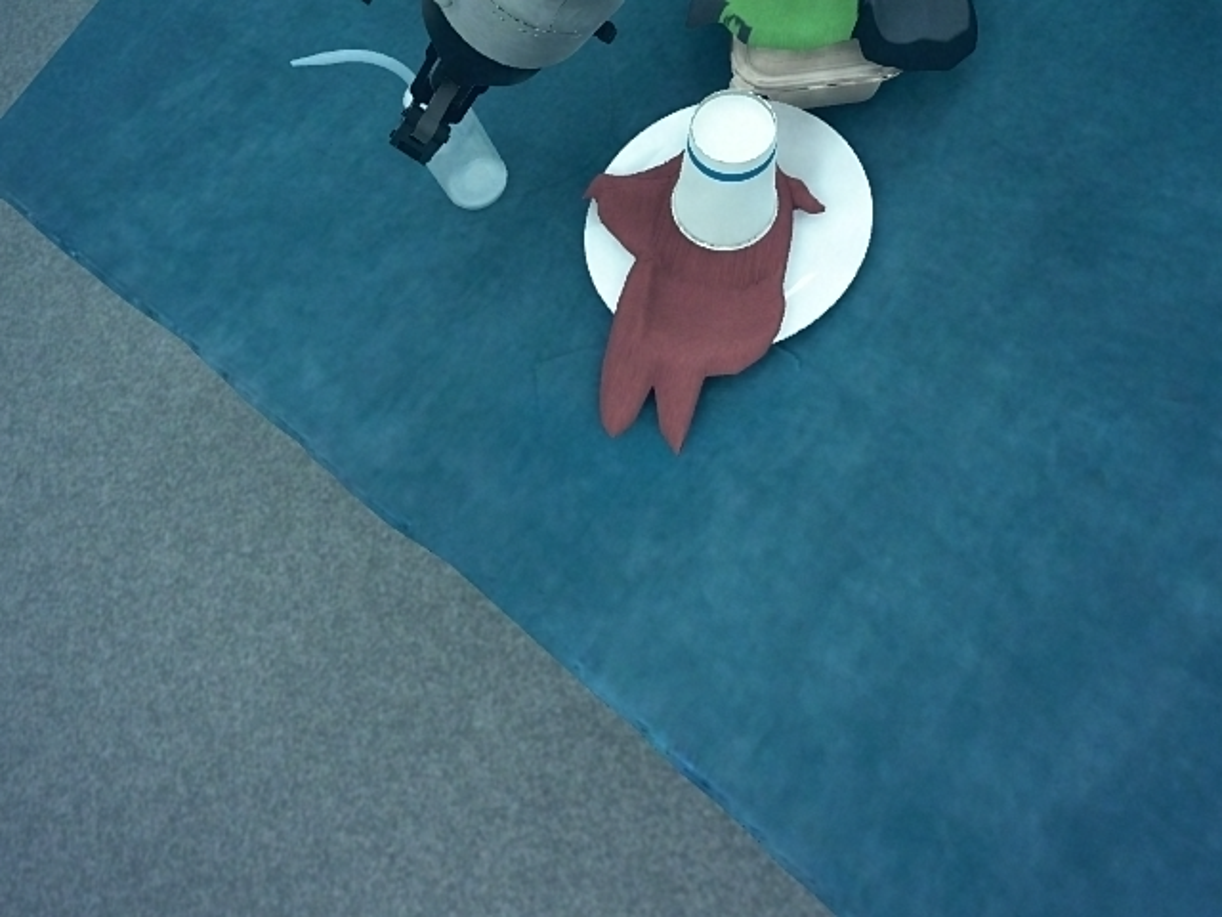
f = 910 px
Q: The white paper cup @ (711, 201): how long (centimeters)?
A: 10.2 centimetres
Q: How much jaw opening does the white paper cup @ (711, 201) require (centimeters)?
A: 5.7 centimetres
